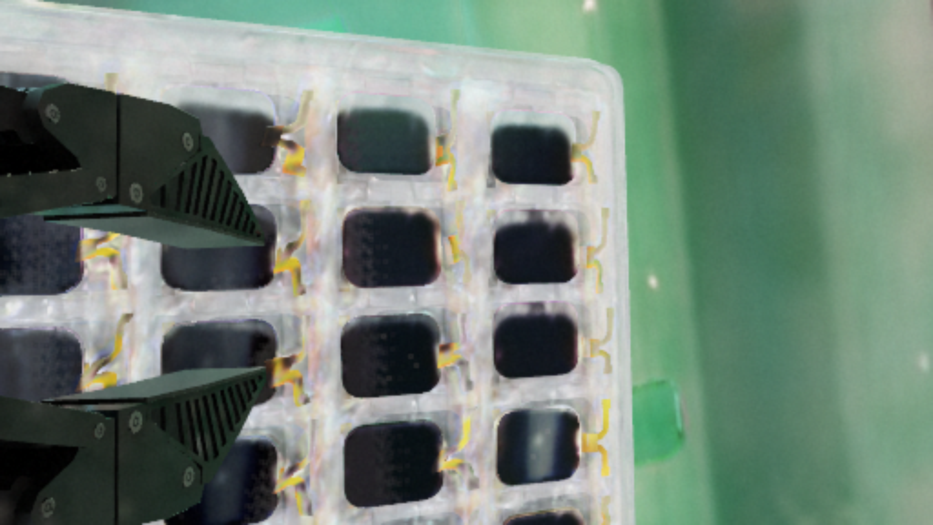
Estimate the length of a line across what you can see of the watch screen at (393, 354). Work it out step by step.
Physical size ≈ 5.1 cm
Endpoints: (341, 358), (453, 350)
Size in pixels = √((453 - 341)² + (358 - 350)²) = 112 px
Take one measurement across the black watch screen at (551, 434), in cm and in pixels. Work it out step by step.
Physical size ≈ 3.6 cm
Endpoints: (549, 406), (557, 481)
Size in pixels = √((557 - 549)² + (481 - 406)²) = 75 px
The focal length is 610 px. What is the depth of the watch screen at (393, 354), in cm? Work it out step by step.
Depth = focal length × physical size / size in pixels = 610 × 5.1 / 112 = 27.8 cm
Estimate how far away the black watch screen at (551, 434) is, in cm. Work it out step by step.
Depth = focal length × physical size / size in pixels = 610 × 3.6 / 75 = 29.3 cm
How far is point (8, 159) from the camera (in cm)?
11.6
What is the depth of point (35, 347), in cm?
23.1
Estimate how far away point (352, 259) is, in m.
0.269
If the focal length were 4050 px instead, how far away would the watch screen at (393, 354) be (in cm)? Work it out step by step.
Depth = focal length × physical size / size in pixels = 4050 × 5.1 / 112 = 184.4 cm
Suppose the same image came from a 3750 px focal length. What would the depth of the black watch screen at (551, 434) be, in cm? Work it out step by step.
Depth = focal length × physical size / size in pixels = 3750 × 3.6 / 75 = 180.0 cm
